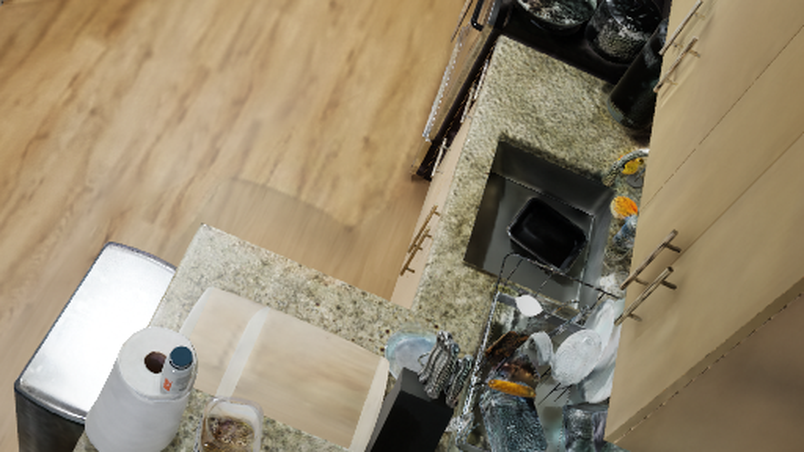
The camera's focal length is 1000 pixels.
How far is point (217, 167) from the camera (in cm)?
361.4
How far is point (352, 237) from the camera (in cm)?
362.3
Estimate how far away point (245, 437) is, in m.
2.03
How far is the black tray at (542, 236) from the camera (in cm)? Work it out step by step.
Physical size ~ 21.4 cm
Edges: (517, 215), (577, 258)
Size in the image = sqrt((577 - 517)**2 + (258 - 215)**2) = 74 px
Depth = focal length * physical size / size in the image = 1000 * 21.4 / 74 = 289.2 cm
